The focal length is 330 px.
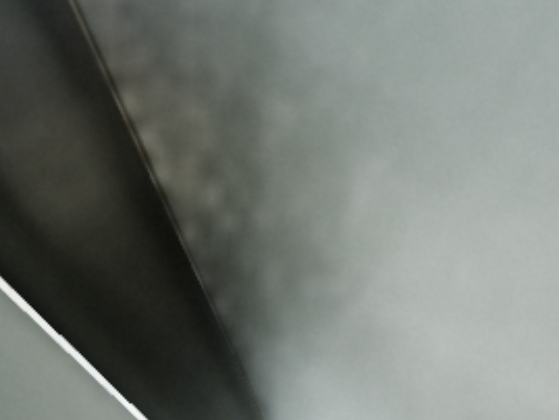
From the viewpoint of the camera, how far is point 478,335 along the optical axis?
0.257ft

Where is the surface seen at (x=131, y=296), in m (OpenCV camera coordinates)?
(-0.085, 0.048, 0.191)

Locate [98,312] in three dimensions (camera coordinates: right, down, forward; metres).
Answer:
(-0.098, 0.054, 0.180)

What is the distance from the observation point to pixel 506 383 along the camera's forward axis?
0.082 meters

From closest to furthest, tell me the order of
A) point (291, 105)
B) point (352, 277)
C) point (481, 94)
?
point (481, 94), point (291, 105), point (352, 277)

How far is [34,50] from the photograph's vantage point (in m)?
0.112

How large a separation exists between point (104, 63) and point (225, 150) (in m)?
0.065

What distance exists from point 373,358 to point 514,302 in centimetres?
6.6

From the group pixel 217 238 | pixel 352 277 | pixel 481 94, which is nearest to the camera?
pixel 481 94

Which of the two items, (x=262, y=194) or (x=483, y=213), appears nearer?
(x=483, y=213)

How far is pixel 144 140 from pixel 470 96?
0.128 meters

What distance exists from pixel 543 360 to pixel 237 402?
0.320 m

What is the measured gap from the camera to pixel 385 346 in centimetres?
11.0

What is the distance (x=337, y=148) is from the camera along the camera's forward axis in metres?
0.072

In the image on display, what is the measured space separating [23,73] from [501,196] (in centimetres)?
15.0

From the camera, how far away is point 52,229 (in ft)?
0.473

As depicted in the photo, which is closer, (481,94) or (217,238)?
(481,94)

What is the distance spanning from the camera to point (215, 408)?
1.014ft

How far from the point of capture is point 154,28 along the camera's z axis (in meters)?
0.089

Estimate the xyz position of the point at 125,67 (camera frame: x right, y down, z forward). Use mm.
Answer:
(-56, -52, 113)

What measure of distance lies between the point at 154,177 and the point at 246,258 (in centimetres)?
6.0

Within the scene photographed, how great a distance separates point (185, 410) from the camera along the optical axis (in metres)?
0.277

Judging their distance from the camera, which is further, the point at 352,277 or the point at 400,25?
the point at 352,277
